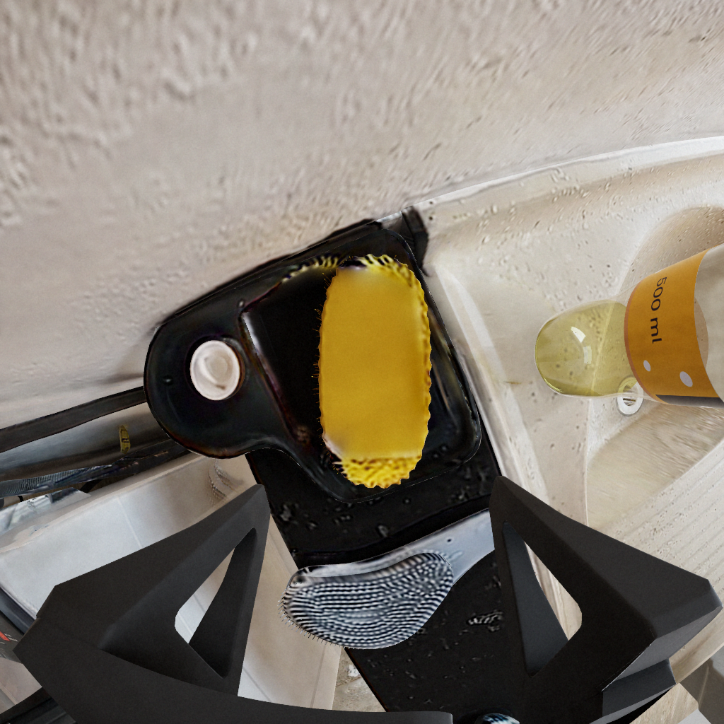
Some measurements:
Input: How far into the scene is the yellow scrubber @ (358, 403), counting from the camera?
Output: Estimated at 18.0 centimetres.
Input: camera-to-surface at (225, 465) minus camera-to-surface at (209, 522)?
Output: Around 54.5 centimetres deeper.
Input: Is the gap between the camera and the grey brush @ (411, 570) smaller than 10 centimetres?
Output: No
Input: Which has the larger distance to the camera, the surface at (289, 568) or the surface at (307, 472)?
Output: That would be the surface at (289, 568).
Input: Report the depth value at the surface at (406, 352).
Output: It's about 18.0 centimetres away.
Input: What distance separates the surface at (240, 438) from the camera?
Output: 21.7 centimetres, roughly.
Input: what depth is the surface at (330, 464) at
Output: Its depth is about 22.4 centimetres.
